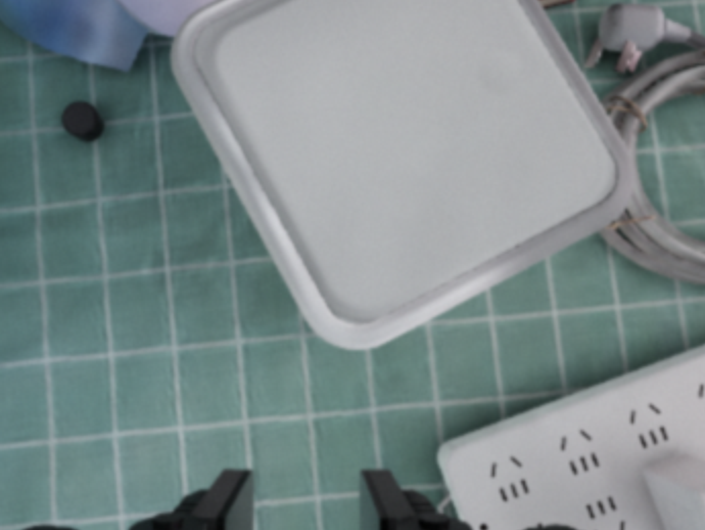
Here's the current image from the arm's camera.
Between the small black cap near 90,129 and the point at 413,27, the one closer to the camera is the point at 413,27.
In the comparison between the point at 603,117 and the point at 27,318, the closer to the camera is the point at 603,117.
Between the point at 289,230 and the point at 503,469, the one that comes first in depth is the point at 289,230.
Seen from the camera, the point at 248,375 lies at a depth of 34.7 cm.
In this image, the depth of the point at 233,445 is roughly 34.2 cm.
